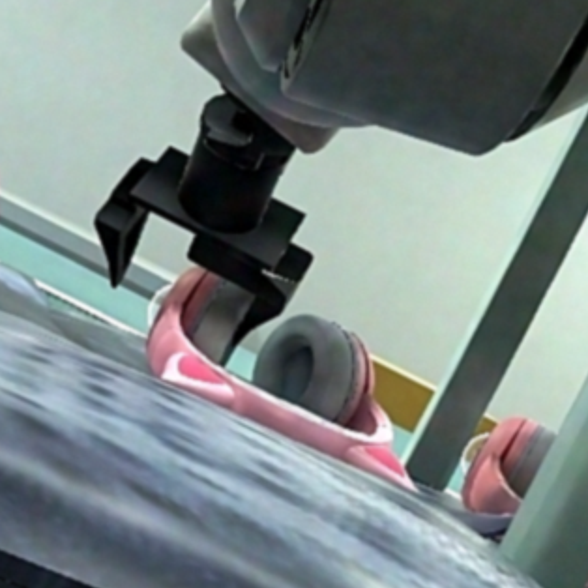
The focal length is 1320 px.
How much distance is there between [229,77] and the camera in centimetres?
63.0

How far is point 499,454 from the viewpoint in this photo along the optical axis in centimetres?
98.2

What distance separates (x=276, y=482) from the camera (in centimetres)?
42.0

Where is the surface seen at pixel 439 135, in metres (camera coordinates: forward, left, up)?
(0.339, -0.037, 0.040)

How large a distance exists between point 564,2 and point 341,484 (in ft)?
0.733

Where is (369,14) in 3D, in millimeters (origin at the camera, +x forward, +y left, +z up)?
(302, -17, 64)

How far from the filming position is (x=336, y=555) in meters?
0.364

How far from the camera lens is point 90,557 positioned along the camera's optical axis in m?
0.293

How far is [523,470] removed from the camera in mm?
975

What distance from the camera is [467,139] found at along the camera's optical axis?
1.103 feet

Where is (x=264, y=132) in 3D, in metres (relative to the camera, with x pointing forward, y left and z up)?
(0.757, 0.017, 0.093)

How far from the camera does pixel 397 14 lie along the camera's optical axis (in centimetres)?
30.1

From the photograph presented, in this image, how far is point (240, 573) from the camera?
315 mm

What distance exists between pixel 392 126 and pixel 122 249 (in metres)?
0.546

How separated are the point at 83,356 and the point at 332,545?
151mm

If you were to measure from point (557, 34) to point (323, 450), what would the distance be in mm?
512
